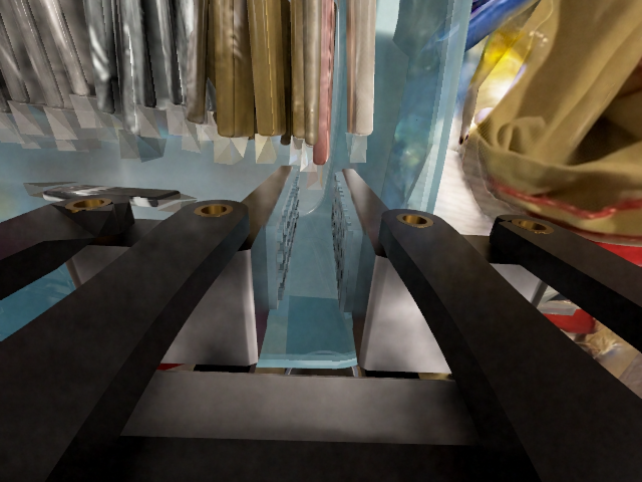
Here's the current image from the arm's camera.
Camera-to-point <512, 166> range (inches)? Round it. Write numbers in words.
six inches
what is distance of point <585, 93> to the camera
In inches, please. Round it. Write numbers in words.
five inches
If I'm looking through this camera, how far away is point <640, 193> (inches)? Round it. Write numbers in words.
five inches
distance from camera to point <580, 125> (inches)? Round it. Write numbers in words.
six inches
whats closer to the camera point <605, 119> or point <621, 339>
point <605, 119>
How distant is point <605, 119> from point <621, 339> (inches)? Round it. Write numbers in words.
sixty-three inches
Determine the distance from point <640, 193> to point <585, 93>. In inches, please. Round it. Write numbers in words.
two inches
